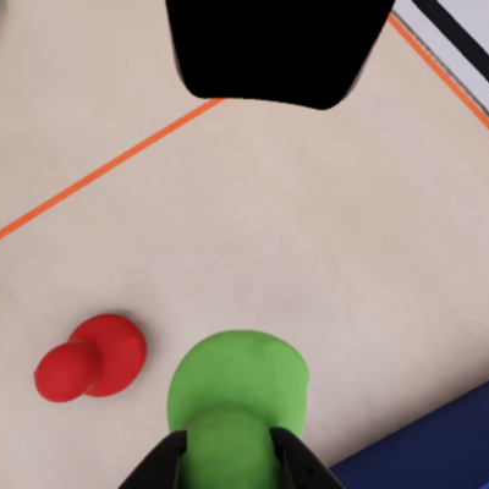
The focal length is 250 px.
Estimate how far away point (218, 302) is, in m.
0.162
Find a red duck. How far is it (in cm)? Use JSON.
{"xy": [115, 356], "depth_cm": 13.5}
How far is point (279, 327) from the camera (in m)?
0.161
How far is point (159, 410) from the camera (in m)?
0.153
